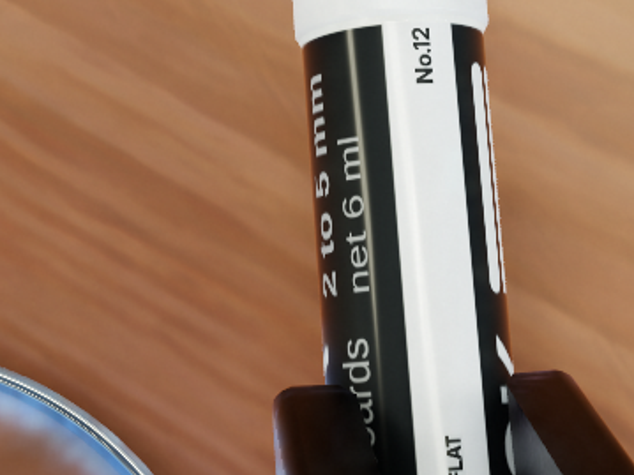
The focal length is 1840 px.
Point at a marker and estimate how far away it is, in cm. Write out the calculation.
Position in the image: (417, 313)
Endpoints: (314, 236), (499, 222)
Size in pixels = sqrt((499 - 314)^2 + (236 - 222)^2) = 186 px
Real size ≈ 1.7 cm
Depth = focal length * real size / size in pixels = 1840 * 1.7 / 186 = 16.8 cm
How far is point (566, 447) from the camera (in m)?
0.150
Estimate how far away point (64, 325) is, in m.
0.253
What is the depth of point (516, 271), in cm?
24.1
